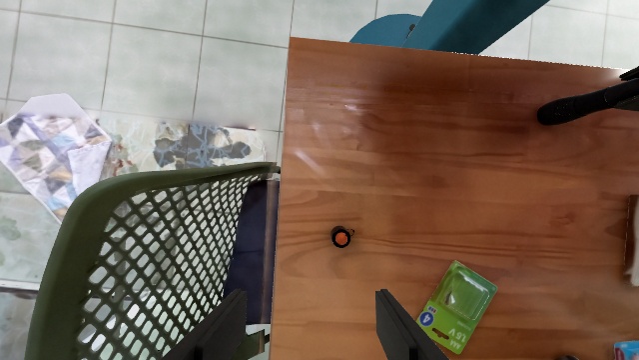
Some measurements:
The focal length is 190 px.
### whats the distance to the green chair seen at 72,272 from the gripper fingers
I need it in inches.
Distance is 13 inches.

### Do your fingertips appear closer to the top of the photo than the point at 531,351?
Yes.

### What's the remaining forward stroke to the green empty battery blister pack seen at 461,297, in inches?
Still 7 inches.

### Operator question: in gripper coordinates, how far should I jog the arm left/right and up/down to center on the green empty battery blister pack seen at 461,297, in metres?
Shift 0.21 metres to the right and 0.08 metres down.

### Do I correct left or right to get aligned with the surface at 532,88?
That's right.

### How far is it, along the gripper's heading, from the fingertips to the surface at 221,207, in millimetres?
Around 320 millimetres to go.

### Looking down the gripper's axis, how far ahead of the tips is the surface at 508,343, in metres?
About 0.20 metres, forward only.

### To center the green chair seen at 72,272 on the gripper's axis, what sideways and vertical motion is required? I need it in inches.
Aligning the claw with the green chair seen at 72,272 in the end effector's frame takes 11 inches to the left and 1 inch down.

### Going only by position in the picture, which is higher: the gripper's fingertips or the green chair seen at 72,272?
The green chair seen at 72,272 is higher in the picture.

